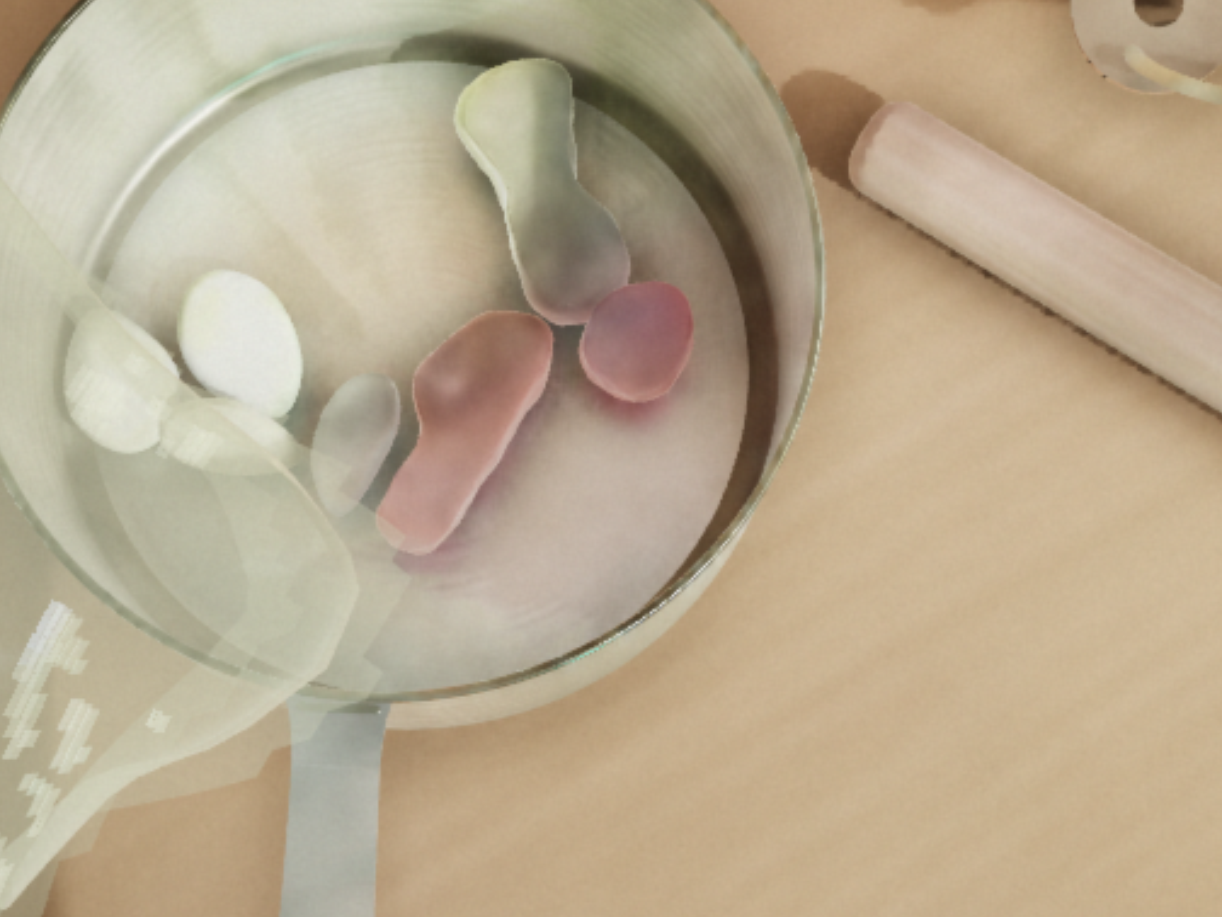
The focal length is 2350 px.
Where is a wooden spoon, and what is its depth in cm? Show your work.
Pixel: (1034, 238)
Endpoints: (1123, 354), (1178, 262)
Size in the image = sqrt((1178 - 1123)^2 + (354 - 262)^2) = 107 px
Physical size ≈ 1.2 cm
Depth = focal length * physical size / size in the image = 2350 * 1.2 / 107 = 26.4 cm
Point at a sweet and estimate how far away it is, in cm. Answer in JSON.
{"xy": [507, 117], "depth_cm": 26.4}
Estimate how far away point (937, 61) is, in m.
0.280
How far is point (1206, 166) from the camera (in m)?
0.279
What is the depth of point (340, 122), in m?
0.274
